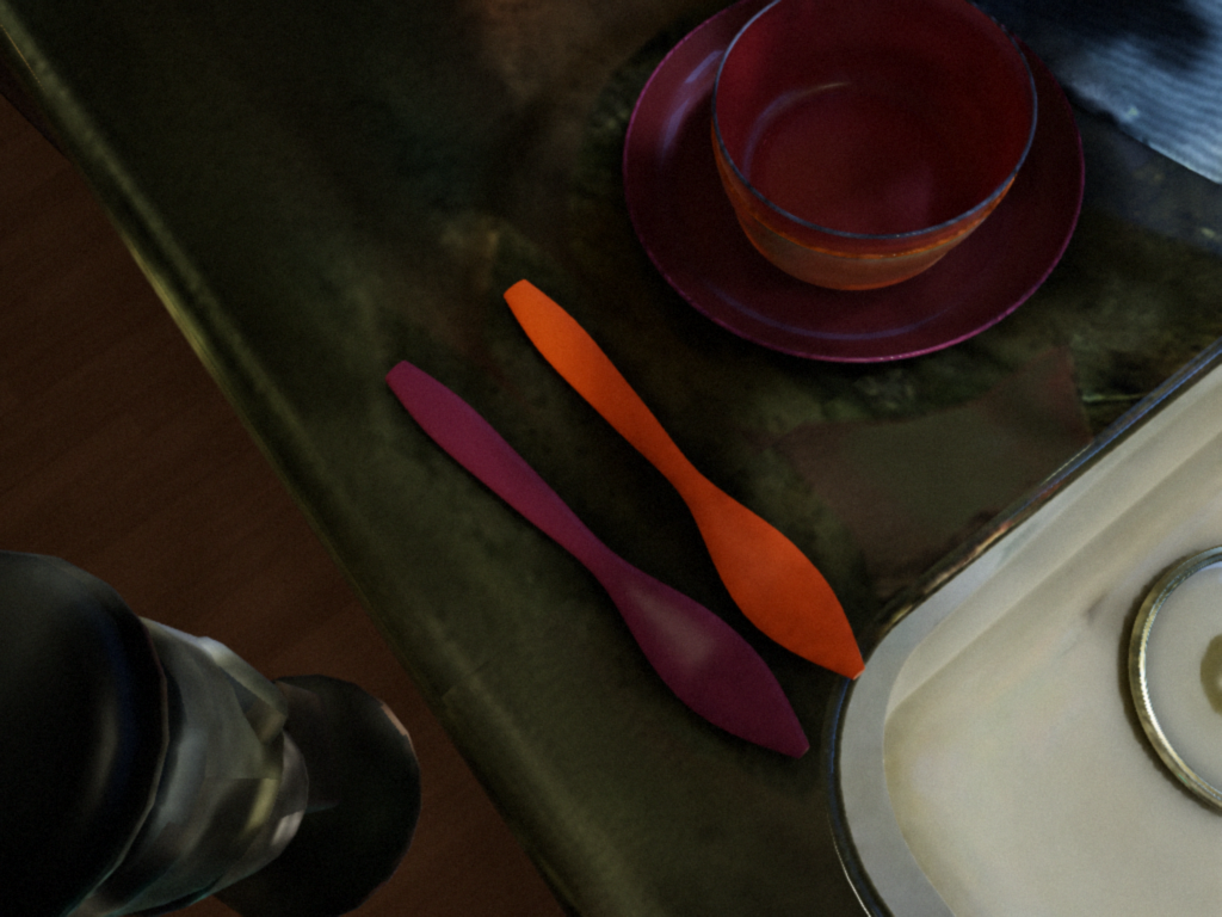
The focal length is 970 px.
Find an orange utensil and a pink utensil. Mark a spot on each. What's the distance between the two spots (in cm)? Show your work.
Orange utensil: pixel (765, 557), depth ≈ 36.9 cm
Pink utensil: pixel (695, 647), depth ≈ 36.0 cm
Difference in the image plane ≈ 4.3 cm
Depth difference = 36.9 − 36.0 = 0.9 cm
Total distance = √(difference in the image plane² + depth difference²) = √(4.3² + 0.9²) = 4.4 cm
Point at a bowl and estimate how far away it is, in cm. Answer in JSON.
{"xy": [882, 270], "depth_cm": 37.1}
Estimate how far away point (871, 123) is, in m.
0.414
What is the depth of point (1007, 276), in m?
0.400
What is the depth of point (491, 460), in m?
0.386
